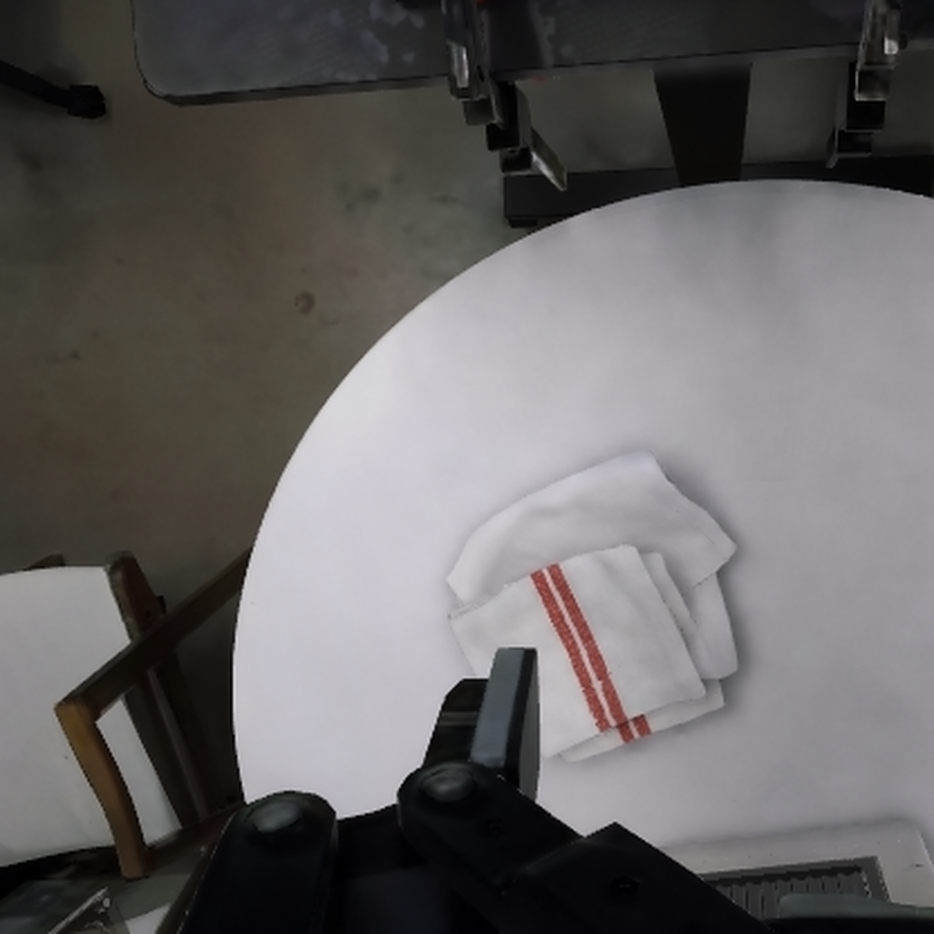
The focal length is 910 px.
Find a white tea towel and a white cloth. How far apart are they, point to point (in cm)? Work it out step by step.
White tea towel: at (603, 677), depth ≈ 73.6 cm
White cloth: at (518, 549), depth ≈ 74.7 cm
Offset in the image plane ≈ 12.3 cm
Depth offset = 74.7 − 73.6 = 1.1 cm
Distance = √(offset in the image plane² + depth offset²) = √(12.3² + 1.1²) = 12.3 cm
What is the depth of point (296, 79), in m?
0.52
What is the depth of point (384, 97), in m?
1.46
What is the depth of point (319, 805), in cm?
10.2
